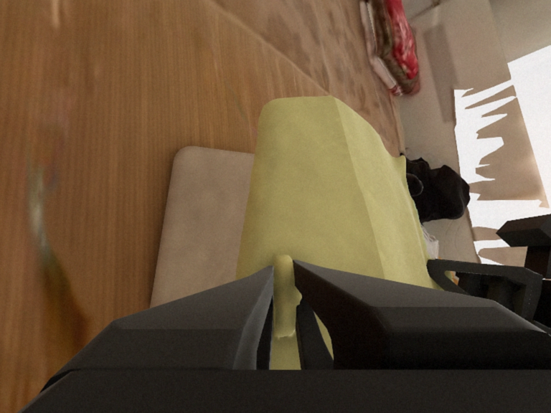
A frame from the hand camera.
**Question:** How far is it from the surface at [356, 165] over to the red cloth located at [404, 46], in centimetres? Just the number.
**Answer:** 128.9

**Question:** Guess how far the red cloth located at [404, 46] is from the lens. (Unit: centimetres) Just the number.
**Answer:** 99.0

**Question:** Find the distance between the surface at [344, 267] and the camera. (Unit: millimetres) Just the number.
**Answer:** 106

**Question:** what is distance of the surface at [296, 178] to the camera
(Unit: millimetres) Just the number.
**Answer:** 117

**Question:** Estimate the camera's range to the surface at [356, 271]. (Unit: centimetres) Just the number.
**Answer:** 10.7

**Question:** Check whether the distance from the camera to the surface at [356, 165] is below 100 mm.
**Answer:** no

